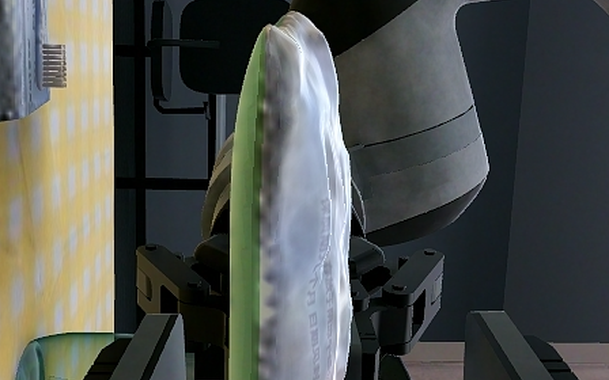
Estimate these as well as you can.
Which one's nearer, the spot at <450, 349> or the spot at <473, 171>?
The spot at <473, 171>
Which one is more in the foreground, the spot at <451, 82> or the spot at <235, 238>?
The spot at <235, 238>
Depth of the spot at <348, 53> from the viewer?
43.9 centimeters
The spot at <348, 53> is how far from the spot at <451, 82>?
6.5 centimeters
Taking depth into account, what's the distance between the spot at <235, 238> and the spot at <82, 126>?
58.0 centimeters
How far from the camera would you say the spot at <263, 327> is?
17.4 centimeters
